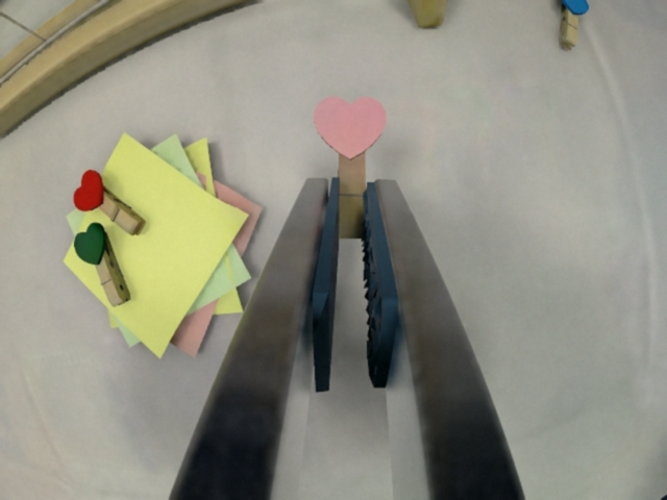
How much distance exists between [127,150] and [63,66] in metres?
0.07

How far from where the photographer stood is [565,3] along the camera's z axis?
0.12 meters

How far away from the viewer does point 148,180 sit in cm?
14.0

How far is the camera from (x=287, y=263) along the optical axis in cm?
5.1

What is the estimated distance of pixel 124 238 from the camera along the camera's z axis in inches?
5.59

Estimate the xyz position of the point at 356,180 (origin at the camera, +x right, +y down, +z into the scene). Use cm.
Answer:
(0.6, -1.8, 8.9)

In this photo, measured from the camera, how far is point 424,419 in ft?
0.09

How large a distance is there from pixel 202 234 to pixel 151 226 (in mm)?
27

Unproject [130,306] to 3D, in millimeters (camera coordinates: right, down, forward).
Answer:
(-96, 27, 144)

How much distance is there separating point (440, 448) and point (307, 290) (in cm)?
2.8

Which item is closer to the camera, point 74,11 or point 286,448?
point 286,448

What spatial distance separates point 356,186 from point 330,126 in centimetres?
1.7

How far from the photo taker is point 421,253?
0.05 meters

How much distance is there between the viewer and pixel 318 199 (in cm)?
7.5

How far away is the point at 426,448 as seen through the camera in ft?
0.08

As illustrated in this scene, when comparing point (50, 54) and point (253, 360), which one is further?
point (50, 54)
